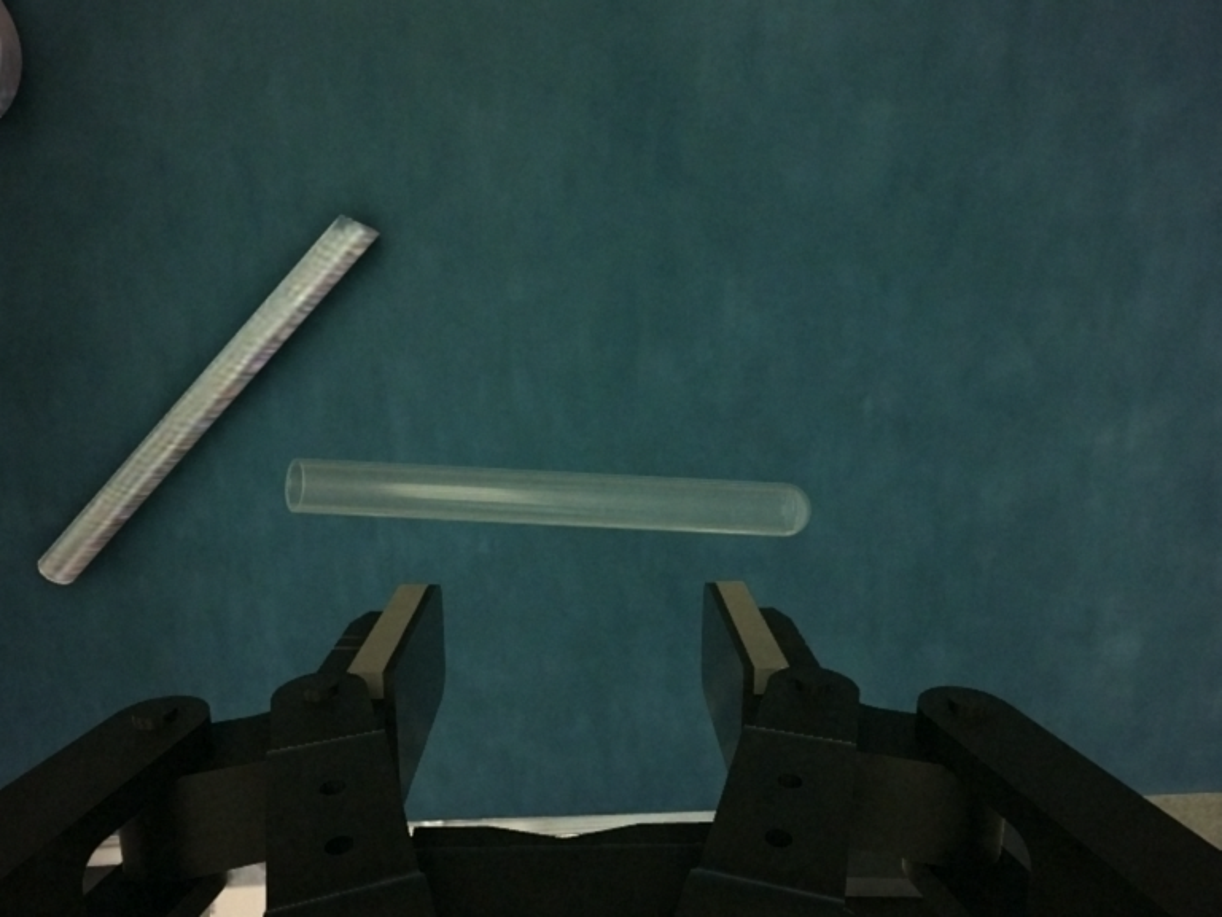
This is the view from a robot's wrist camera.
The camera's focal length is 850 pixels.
Prompt: What is the depth value of the thin grey tube at 269,327? Answer in a sentence.
Response: Relative to the camera, the thin grey tube at 269,327 sits at a depth of 309 millimetres.

Prompt: Estimate the physical length of the clear test tube at 699,508 from the picture. Answer in a sentence.
Response: Taking its longest dimension, the clear test tube at 699,508 measures about 198 millimetres.

Prompt: How wide must the gripper open to fit around the clear test tube at 699,508? Answer in a sentence.
Response: The width of the clear test tube at 699,508 is 21 millimetres.

